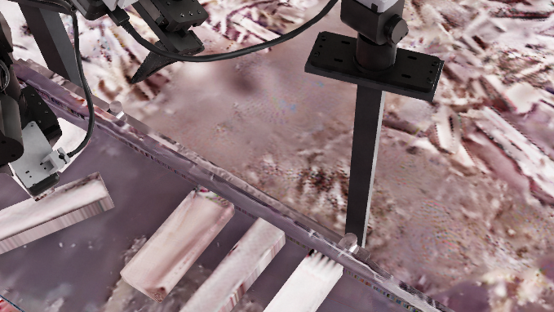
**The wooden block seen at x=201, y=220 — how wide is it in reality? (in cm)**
6.7

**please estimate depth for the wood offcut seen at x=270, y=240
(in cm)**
92.1

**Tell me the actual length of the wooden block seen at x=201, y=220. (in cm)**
17.1

